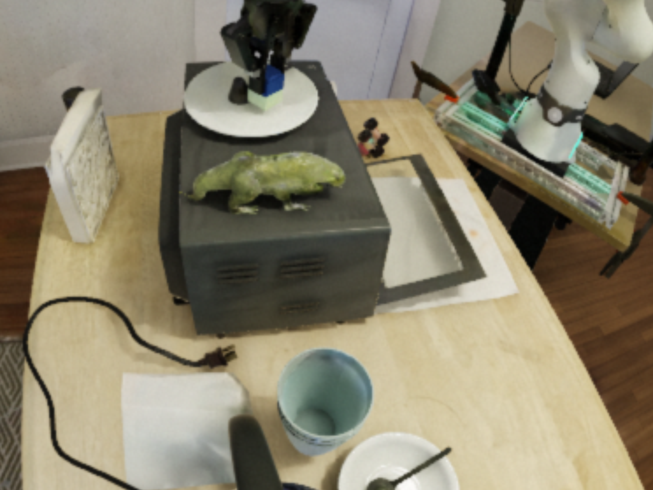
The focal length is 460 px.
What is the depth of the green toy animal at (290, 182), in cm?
46.3
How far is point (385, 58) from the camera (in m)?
2.072
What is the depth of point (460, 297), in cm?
67.3
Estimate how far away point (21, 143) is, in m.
1.825
